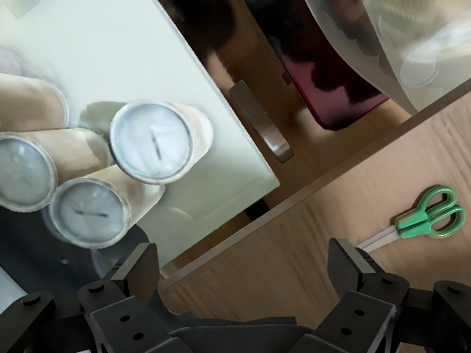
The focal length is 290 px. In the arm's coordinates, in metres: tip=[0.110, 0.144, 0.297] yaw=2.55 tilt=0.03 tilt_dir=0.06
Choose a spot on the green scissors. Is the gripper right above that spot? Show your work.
Green scissors: pixel (408, 223)
Going straight down, the gripper lands at: (245, 174)
Error right in the picture ~ 0.158 m
Error up in the picture ~ -0.037 m
Picture right, in the arm's axes = (cos(yaw), sin(yaw)) = (cos(2.55), sin(2.55)) = (-0.830, 0.558)
Picture up, in the arm's axes = (-sin(yaw), cos(yaw)) = (-0.558, -0.830)
Move = error right * picture right + error up * picture up = 0.158 * (-0.830, 0.558) + (-0.037) * (-0.558, -0.830) = (-0.110, 0.119) m
Target = tip + move = (0.110, 0.144) + (-0.110, 0.119) = (0.000, 0.263) m
Length of the move = sqrt((-0.110)**2 + 0.119**2) = 0.162 m
Lined up (within 0.02 m)? 0.162 >= 0.02, so no
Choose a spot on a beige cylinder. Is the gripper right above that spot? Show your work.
Beige cylinder: pixel (83, 206)
Going straight down, the gripper lands at: (245, 174)
Error right in the picture ~ -0.138 m
Error up in the picture ~ -0.002 m
Picture right, in the arm's axes = (cos(yaw), sin(yaw)) = (cos(2.55), sin(2.55)) = (-0.830, 0.558)
Picture up, in the arm's axes = (-sin(yaw), cos(yaw)) = (-0.558, -0.830)
Move = error right * picture right + error up * picture up = -0.138 * (-0.830, 0.558) + (-0.002) * (-0.558, -0.830) = (0.116, -0.075) m
Target = tip + move = (0.110, 0.144) + (0.116, -0.075) = (0.226, 0.069) m
Length of the move = sqrt(0.116**2 + (-0.075)**2) = 0.138 m
Lined up (within 0.02 m)? 0.138 >= 0.02, so no
